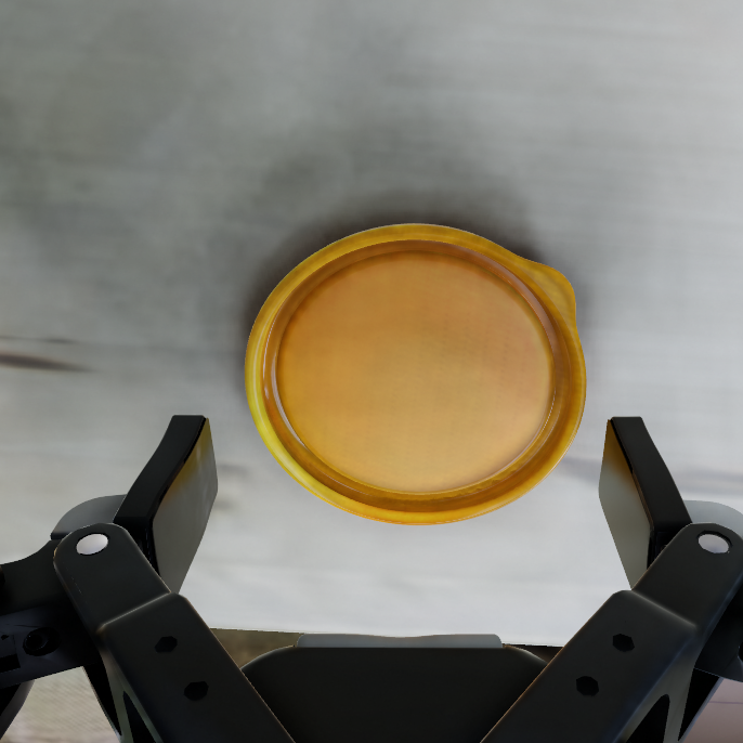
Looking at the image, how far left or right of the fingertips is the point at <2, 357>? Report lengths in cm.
left by 9.8
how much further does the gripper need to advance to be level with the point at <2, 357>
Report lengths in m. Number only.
0.008
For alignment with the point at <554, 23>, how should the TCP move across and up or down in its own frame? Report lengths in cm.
right by 2.8, then up by 8.6
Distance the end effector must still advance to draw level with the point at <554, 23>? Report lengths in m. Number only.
0.008
